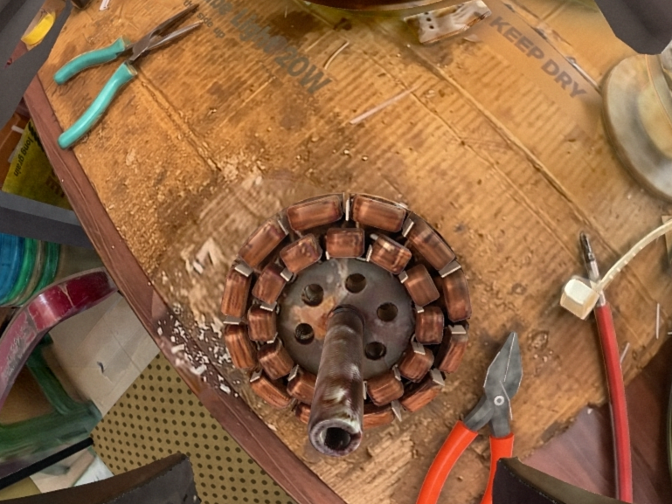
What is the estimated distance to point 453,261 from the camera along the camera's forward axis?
185mm

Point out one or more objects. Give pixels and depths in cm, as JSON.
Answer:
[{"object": "teal long nose pliers", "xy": [122, 48], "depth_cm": 27.8}, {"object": "orange handled wire cutters", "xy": [497, 379], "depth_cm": 20.9}, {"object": "long red screwdriver", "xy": [616, 378], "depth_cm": 19.8}, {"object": "copper wound motor stator", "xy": [333, 361], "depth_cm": 13.6}]

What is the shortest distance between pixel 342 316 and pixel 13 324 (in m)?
0.49

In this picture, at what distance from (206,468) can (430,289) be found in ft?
2.41

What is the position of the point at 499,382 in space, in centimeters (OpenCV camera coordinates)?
(9.7, 7.9, 20.9)

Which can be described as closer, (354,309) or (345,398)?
(345,398)

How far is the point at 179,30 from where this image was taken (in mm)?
274

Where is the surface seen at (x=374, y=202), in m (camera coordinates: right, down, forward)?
(0.017, -0.022, 0.172)

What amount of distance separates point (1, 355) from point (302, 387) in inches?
19.69

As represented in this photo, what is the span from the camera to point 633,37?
1.1 cm

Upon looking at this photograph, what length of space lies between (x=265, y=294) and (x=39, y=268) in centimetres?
91.1

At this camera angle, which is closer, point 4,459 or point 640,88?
point 640,88

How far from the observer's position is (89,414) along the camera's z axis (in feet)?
3.56

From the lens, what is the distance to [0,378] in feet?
1.27

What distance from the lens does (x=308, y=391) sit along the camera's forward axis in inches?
7.52

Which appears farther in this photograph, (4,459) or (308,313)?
(4,459)

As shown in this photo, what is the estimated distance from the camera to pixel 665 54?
0.15m

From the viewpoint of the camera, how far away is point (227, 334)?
191 mm
